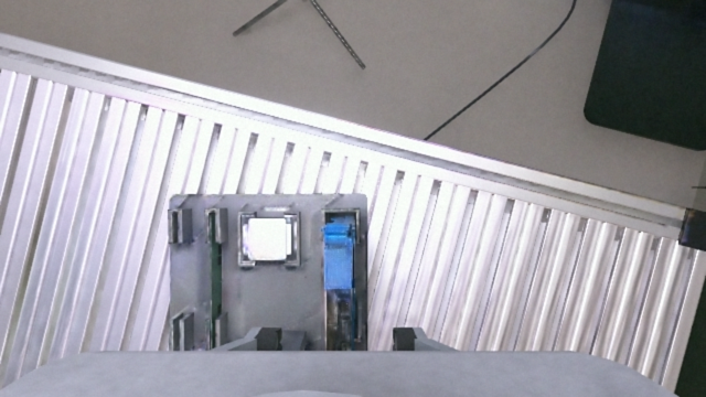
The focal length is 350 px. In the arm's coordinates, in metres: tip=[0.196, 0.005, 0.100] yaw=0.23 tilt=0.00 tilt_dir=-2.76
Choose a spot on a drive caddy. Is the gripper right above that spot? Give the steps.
Drive caddy: pixel (333, 289)
Going straight down, the gripper lands at: (340, 314)
Error right in the image ≈ -0.005 m
Error up in the image ≈ 0.015 m
Image right, in the arm's axes = (cos(yaw), sin(yaw)) = (cos(0.23), sin(0.23)) = (0.974, 0.228)
Image up, in the arm's axes = (-sin(yaw), cos(yaw)) = (-0.228, 0.974)
Move = error right × image right + error up × image up = -0.005 × (0.974, 0.228) + 0.015 × (-0.228, 0.974) = (-0.008, 0.013) m
Goal = tip + move = (0.196, 0.005) + (-0.008, 0.013) = (0.188, 0.018) m
Length of the move = √((-0.008)² + 0.013²) = 0.015 m
Lined up (within 0.02 m)? 0.015 < 0.02, so yes
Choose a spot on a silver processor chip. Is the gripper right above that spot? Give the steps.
Silver processor chip: pixel (258, 242)
Going straight down, the gripper lands at: (340, 314)
Error right in the image ≈ -0.088 m
Error up in the image ≈ 0.028 m
Image right, in the arm's axes = (cos(yaw), sin(yaw)) = (cos(0.23), sin(0.23)) = (0.974, 0.228)
Image up, in the arm's axes = (-sin(yaw), cos(yaw)) = (-0.228, 0.974)
Move = error right × image right + error up × image up = -0.088 × (0.974, 0.228) + 0.028 × (-0.228, 0.974) = (-0.092, 0.007) m
Goal = tip + move = (0.196, 0.005) + (-0.092, 0.007) = (0.104, 0.012) m
Length of the move = √((-0.092)² + 0.007²) = 0.092 m
Lined up (within 0.02 m)? 0.092 ≥ 0.02, so no
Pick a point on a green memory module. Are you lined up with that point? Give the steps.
Green memory module: pixel (217, 272)
Going straight down, the gripper lands at: (340, 314)
Error right in the image ≈ -0.129 m
Error up in the image ≈ -0.005 m (measured parallel to the ground, though from here the point appears above the landing spot)
Image right, in the arm's axes = (cos(yaw), sin(yaw)) = (cos(0.23), sin(0.23)) = (0.974, 0.228)
Image up, in the arm's axes = (-sin(yaw), cos(yaw)) = (-0.228, 0.974)
Move = error right × image right + error up × image up = -0.129 × (0.974, 0.228) + (-0.005) × (-0.228, 0.974) = (-0.125, -0.034) m
Goal = tip + move = (0.196, 0.005) + (-0.125, -0.034) = (0.071, -0.029) m
Length of the move = √((-0.125)² + (-0.034)²) = 0.130 m
Lined up (within 0.02 m)? 0.130 ≥ 0.02, so no
